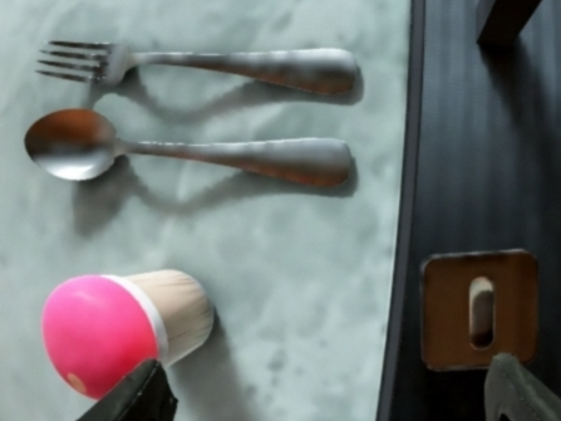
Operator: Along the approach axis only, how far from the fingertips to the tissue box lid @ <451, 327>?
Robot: 23.1 cm
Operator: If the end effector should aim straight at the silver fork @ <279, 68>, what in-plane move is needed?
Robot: 2.3 cm to the left and 3.8 cm up
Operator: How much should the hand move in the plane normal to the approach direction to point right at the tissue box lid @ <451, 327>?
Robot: 12.2 cm to the right and 23.6 cm down
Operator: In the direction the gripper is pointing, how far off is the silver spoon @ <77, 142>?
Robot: 14.7 cm
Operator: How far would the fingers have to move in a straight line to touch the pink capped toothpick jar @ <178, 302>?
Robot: 10.7 cm
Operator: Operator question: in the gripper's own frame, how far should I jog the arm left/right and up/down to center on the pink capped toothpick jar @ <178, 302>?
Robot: 6.5 cm to the left and 4.5 cm down
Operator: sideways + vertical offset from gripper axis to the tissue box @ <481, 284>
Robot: 15.4 cm to the right and 20.3 cm down
